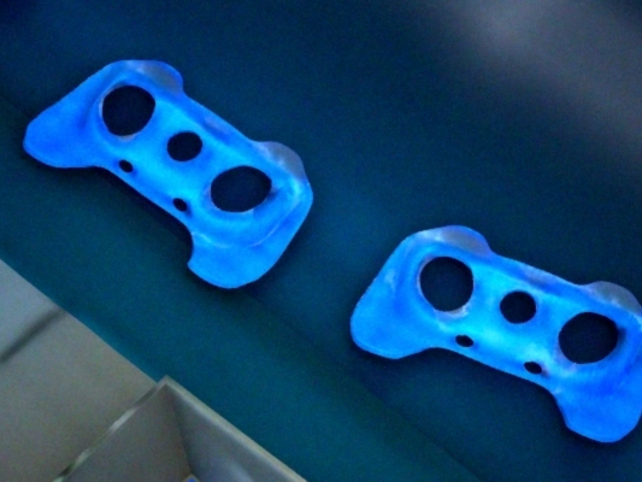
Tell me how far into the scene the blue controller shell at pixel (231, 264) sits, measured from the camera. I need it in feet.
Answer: About 4.2 feet.
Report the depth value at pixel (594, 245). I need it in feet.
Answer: About 4.3 feet.
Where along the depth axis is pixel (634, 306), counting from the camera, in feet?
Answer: About 4.2 feet.
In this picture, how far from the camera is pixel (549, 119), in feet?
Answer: About 4.4 feet.
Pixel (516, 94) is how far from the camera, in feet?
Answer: About 4.4 feet.
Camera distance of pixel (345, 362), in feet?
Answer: About 4.1 feet.
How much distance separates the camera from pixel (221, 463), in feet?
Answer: About 3.9 feet.
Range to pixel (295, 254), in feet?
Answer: About 4.2 feet.
